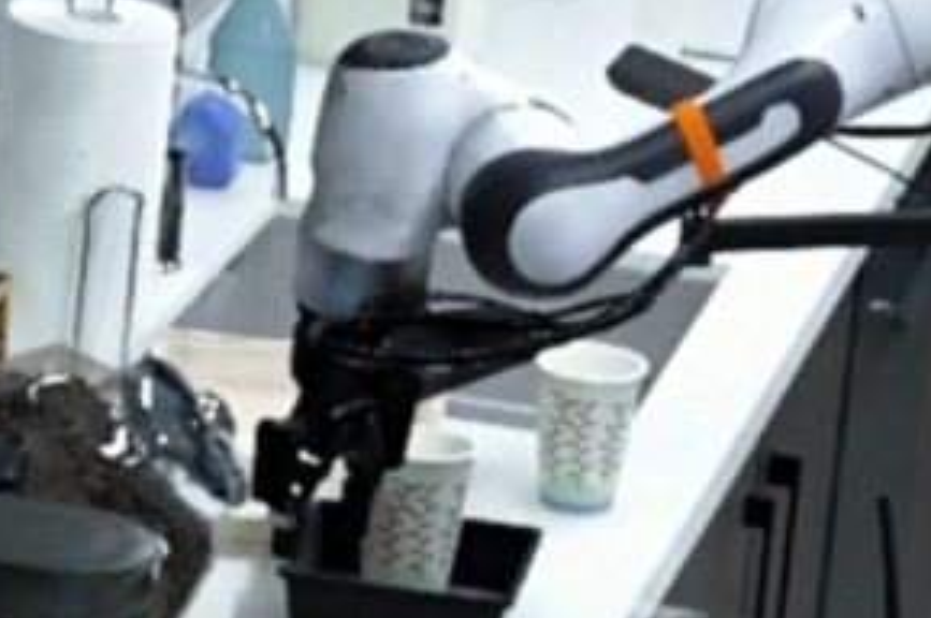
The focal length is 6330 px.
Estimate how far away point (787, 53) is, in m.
4.017
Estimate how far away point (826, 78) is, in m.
4.016
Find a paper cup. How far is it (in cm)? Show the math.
Location: (597, 413)
Opposite edges: (555, 511), (596, 344)
Apparent size = √((596 - 555)² + (511 - 344)²) = 172 px
Real size ≈ 13.5 cm
Distance from the camera = focal length × real size / apparent size = 6330 × 13.5 / 172 = 496.8 cm
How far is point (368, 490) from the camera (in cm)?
416.3
